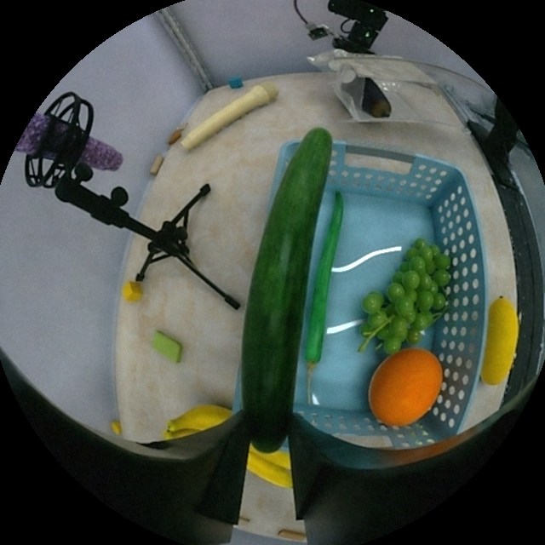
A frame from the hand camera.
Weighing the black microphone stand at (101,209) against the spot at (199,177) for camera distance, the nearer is the black microphone stand at (101,209).
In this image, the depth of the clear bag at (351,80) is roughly 7.2 inches.
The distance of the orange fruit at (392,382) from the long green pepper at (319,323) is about 3.8 inches.
